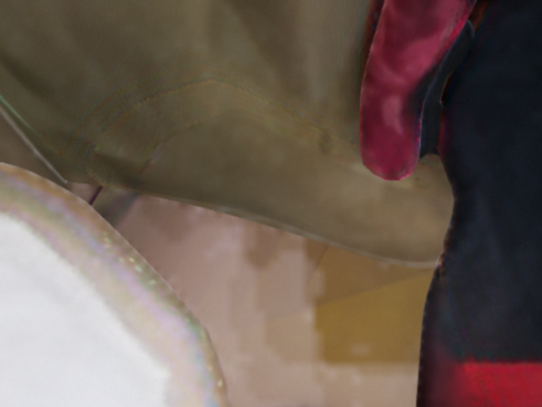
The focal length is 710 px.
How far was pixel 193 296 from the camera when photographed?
0.388 meters

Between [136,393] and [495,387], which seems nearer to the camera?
[136,393]

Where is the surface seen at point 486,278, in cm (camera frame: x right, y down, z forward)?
(7.1, 2.5, 23.7)

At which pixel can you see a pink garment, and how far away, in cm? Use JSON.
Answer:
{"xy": [415, 51], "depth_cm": 21.1}

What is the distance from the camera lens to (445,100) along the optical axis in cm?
23.6

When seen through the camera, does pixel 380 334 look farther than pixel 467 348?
Yes

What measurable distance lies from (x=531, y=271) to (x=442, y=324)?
1.33 inches

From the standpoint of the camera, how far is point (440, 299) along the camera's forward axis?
0.791 ft

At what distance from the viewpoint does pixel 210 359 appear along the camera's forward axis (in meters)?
0.147

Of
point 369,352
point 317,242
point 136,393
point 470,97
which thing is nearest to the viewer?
point 136,393

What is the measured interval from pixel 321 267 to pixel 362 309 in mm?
32

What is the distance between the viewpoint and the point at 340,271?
38.3cm

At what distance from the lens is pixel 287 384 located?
364mm

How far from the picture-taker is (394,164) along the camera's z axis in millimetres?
227

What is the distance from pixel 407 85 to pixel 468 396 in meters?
0.109

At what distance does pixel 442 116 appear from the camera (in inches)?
9.36

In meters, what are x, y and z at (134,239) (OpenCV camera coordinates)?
(-0.079, 0.021, 0.402)

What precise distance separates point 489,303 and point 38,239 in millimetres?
151
